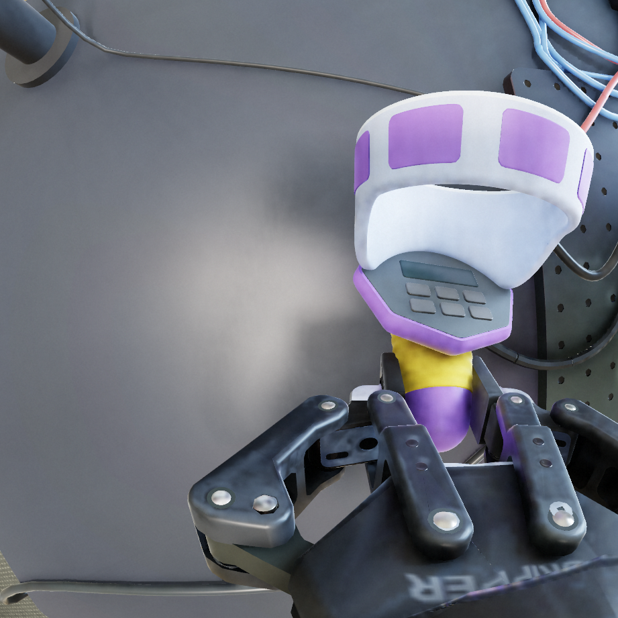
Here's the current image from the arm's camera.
fingertip plane to the cord at (x=524, y=362): 54 mm
required lateral move for the cord at (x=524, y=362): Right
